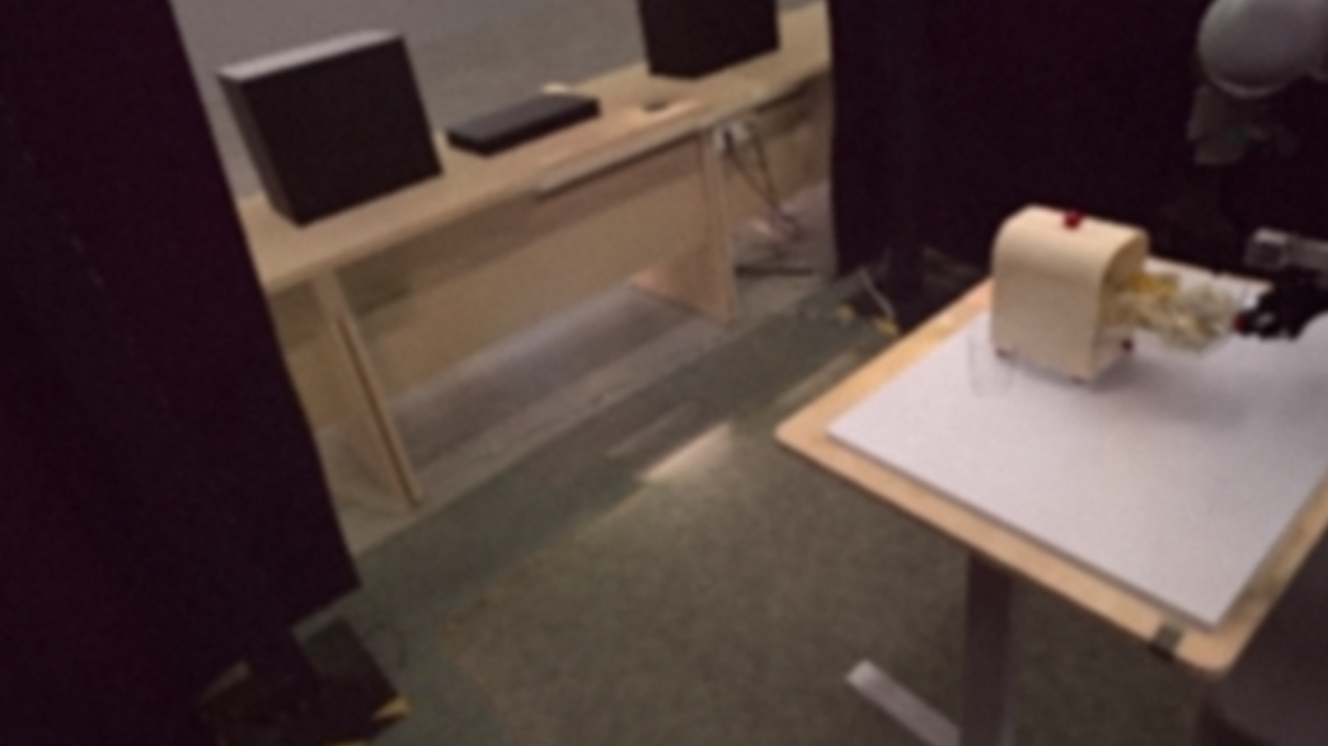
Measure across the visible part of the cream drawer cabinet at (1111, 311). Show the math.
Real size ≈ 20.3 cm
Endpoints: (1094, 376), (1134, 230)
Size in the image = sqrt((1134 - 1094)^2 + (376 - 230)^2) = 151 px
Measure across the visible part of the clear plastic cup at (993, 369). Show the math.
Real size ≈ 10.9 cm
Endpoints: (993, 320), (993, 396)
Size in the image = 396 - 320 = 76 px
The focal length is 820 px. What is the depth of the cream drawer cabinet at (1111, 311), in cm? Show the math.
Depth = focal length * real size / size in the image = 820 * 20.3 / 151 = 110.2 cm
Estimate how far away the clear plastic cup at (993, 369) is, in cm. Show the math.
Depth = focal length * real size / size in the image = 820 * 10.9 / 76 = 117.6 cm
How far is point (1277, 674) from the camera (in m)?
1.21
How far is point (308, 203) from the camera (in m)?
2.08
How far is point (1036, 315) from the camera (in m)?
1.16
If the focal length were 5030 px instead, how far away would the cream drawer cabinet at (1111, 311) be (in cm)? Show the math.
Depth = focal length * real size / size in the image = 5030 * 20.3 / 151 = 676.2 cm
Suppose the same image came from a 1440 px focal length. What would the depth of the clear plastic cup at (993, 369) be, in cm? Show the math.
Depth = focal length * real size / size in the image = 1440 * 10.9 / 76 = 206.5 cm
